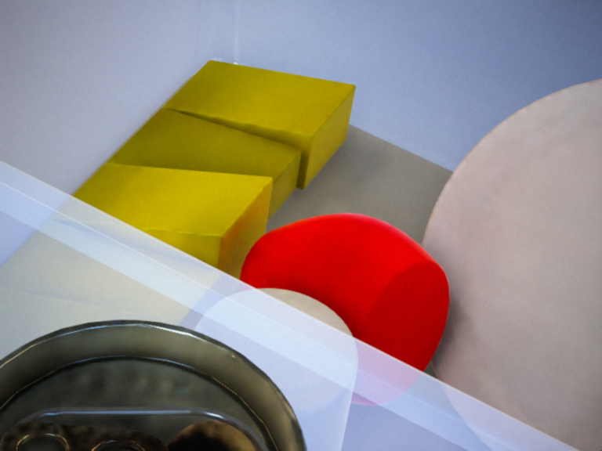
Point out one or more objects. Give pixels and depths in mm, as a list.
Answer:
- yellow toy block (244, 95): 452 mm

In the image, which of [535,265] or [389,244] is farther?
[535,265]

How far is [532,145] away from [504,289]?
40mm

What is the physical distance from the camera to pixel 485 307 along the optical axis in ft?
1.31

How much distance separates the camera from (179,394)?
24.7cm

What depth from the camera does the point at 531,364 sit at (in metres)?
0.39

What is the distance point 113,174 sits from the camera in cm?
42.8

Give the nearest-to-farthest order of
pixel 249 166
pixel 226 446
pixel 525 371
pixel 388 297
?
pixel 226 446 → pixel 388 297 → pixel 525 371 → pixel 249 166

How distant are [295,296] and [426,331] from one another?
0.164 ft

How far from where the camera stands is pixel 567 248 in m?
0.40

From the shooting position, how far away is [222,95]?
454 mm

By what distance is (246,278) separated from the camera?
1.280 ft

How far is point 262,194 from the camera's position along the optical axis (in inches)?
15.82

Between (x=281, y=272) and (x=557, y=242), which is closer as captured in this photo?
(x=281, y=272)

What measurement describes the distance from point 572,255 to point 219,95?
11.7 cm

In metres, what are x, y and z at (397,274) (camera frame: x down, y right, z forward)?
(0.012, 0.023, 0.367)

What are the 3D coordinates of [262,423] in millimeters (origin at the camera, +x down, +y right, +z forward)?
(31, -6, 247)

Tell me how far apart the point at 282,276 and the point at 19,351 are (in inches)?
5.39
